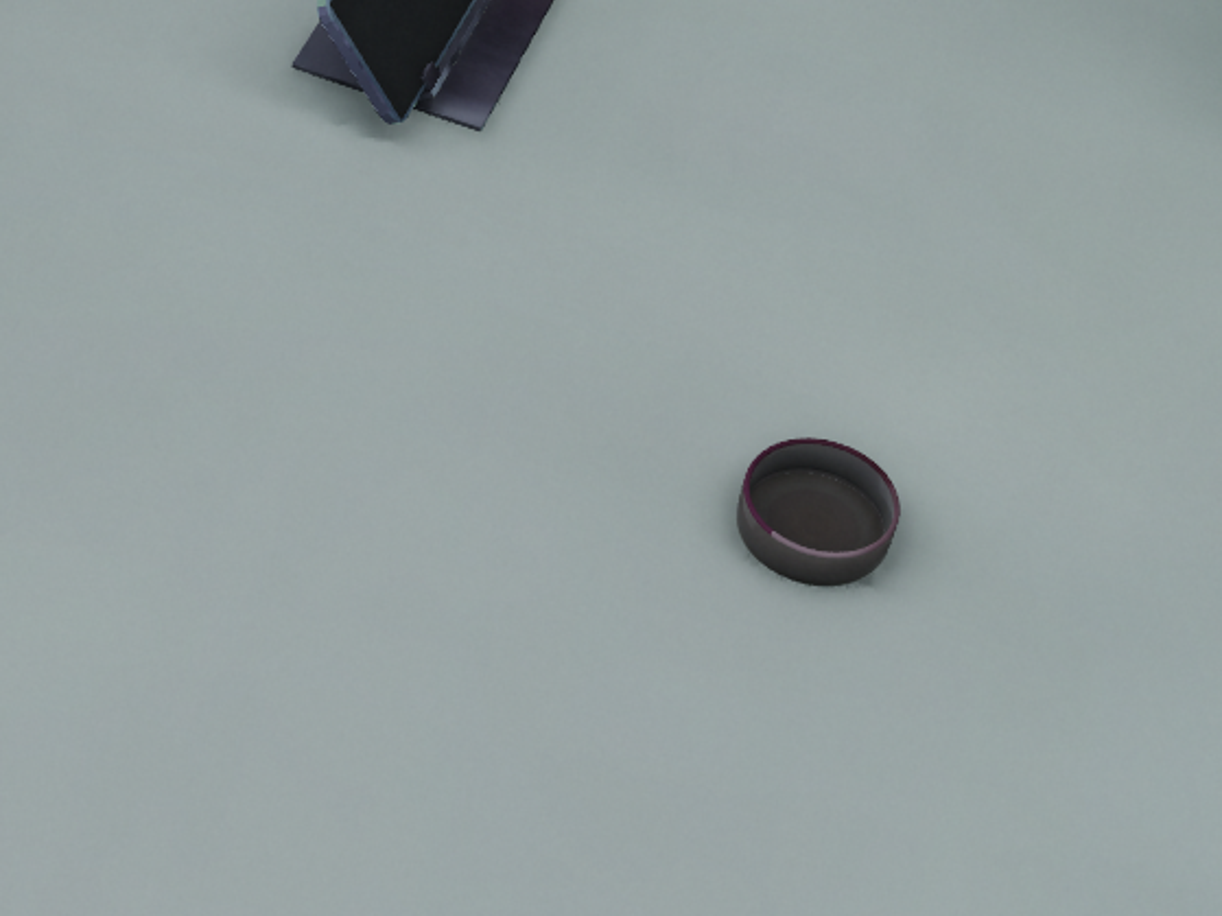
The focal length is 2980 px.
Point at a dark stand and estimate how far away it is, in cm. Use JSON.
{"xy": [495, 38], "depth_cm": 144.8}
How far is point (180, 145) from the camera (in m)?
1.354
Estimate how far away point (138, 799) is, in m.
1.109
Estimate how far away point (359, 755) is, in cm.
114.5
